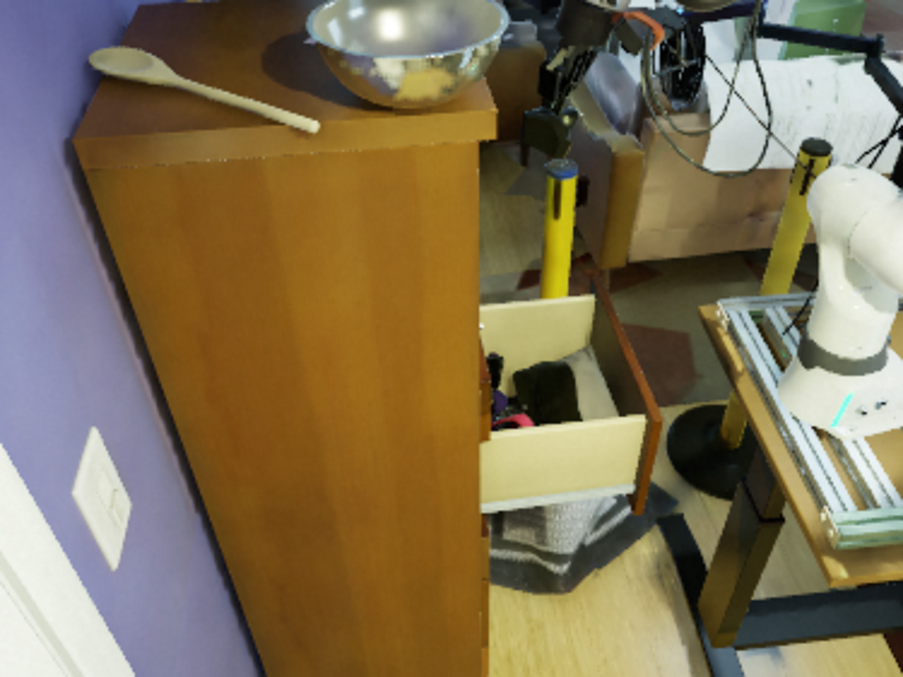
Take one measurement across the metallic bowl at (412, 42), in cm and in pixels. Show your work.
Physical span ~ 16.9 cm
Opposite edges: (318, 46), (497, 46)
Span in the image = 497 - 318 = 179 px
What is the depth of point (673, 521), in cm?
201.4
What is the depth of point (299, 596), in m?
1.270
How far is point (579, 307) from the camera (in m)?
1.420
